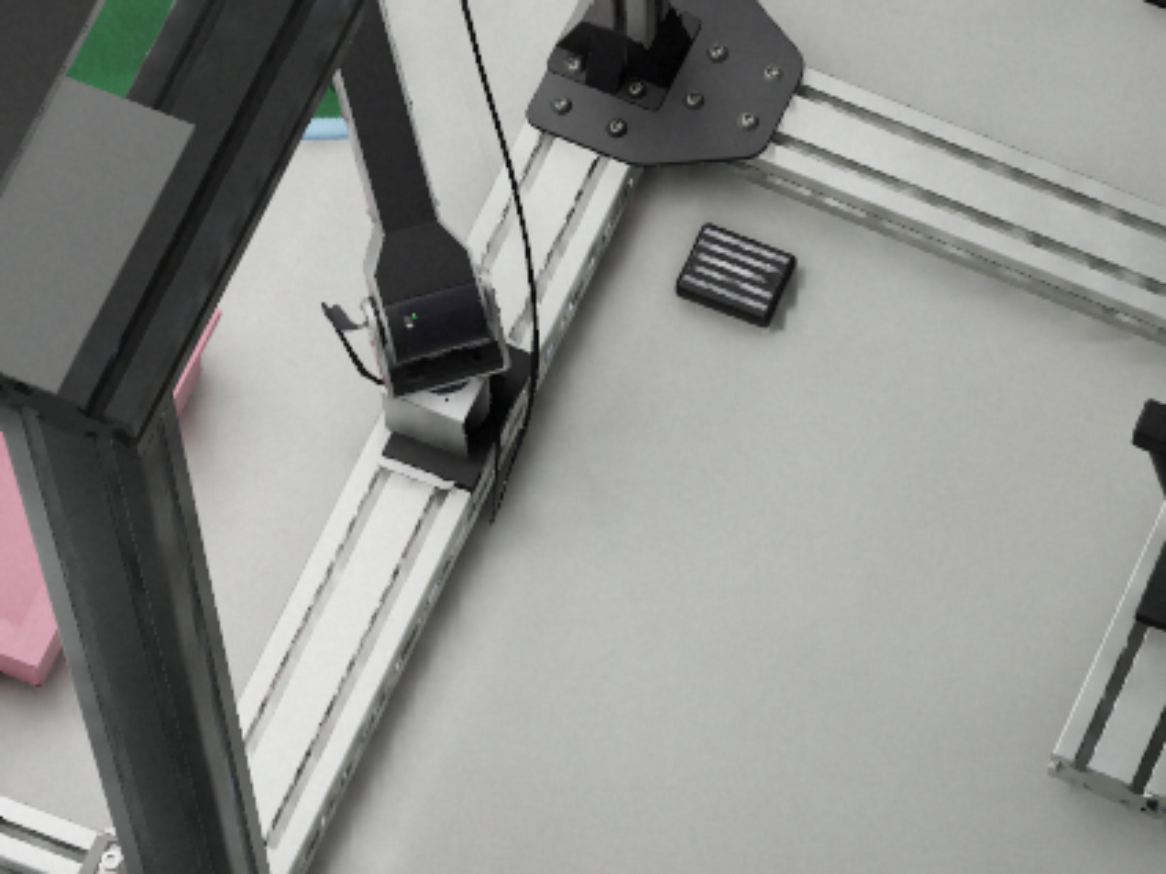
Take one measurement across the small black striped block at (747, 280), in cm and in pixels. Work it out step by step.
Real size ≈ 7.0 cm
Opposite edges: (687, 257), (784, 294)
Size in pixels = √((784 - 687)² + (294 - 257)²) = 104 px
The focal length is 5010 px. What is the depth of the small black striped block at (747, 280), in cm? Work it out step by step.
Depth = focal length × real size / size in pixels = 5010 × 7.0 / 104 = 337.2 cm
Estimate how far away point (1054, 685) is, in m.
3.29
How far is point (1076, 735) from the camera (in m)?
3.24
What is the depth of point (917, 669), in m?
3.29
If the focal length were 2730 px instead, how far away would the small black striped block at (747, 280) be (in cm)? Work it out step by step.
Depth = focal length × real size / size in pixels = 2730 × 7.0 / 104 = 183.8 cm
